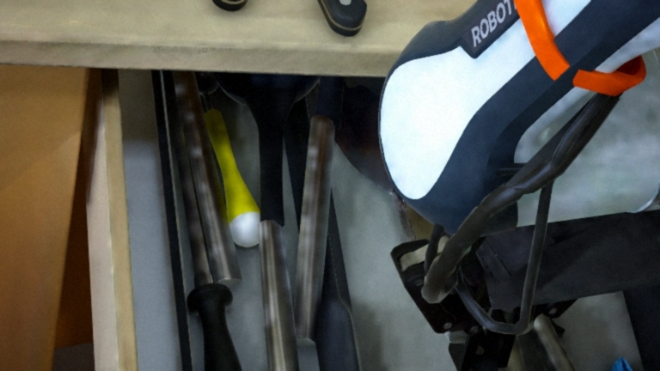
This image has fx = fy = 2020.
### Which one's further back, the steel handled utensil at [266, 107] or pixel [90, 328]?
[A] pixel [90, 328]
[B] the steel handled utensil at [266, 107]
A

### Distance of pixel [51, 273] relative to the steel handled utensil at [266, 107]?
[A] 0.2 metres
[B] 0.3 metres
A

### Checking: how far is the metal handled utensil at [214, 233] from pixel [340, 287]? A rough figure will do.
0.1 metres.

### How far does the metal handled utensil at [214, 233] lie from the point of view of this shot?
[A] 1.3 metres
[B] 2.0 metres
A

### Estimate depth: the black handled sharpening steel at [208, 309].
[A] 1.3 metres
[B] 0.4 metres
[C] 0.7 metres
A

